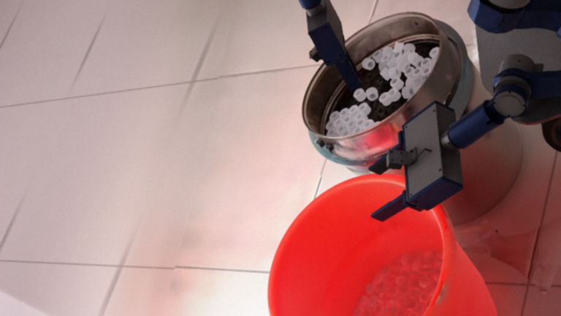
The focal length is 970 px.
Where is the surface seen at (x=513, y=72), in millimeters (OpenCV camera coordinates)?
(348, -127, 1454)

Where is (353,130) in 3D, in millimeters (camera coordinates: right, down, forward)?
(145, -54, 1919)

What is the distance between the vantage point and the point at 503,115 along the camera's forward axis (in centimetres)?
146.4

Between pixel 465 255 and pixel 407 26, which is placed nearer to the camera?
pixel 465 255

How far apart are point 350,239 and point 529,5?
29.60 inches

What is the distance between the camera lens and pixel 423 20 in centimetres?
192.6

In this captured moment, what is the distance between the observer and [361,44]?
2035 millimetres

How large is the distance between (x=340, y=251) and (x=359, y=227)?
65mm

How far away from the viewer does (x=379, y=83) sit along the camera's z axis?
199.5cm

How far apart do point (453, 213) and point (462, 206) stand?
28 mm

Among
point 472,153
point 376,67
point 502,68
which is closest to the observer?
point 502,68

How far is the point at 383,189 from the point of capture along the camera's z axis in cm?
182.2

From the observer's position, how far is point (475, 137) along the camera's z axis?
1491 mm

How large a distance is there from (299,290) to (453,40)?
578 mm

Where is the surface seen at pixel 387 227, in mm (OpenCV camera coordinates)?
(212, 137, 1930)

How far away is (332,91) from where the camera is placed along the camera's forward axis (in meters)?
2.04

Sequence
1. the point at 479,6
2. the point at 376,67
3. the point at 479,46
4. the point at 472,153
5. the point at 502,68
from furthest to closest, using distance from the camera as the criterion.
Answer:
the point at 376,67
the point at 472,153
the point at 479,46
the point at 502,68
the point at 479,6

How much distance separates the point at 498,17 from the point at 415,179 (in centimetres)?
34.0

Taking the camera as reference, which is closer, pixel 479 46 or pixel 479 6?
pixel 479 6

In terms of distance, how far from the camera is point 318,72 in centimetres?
202.2

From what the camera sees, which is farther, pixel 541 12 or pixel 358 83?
pixel 358 83

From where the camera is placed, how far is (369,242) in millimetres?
1959

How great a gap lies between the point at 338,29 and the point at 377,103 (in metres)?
0.17
